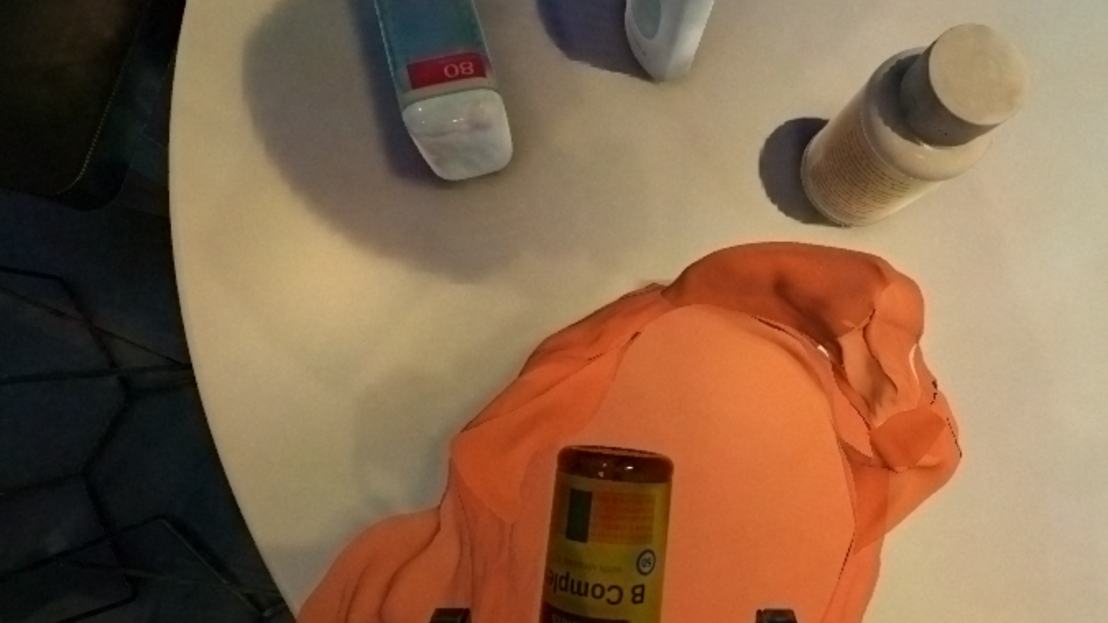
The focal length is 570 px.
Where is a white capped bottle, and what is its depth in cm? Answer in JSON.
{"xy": [890, 158], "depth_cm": 23.0}
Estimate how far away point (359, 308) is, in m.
0.267
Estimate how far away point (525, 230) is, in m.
0.280
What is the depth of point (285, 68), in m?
0.278
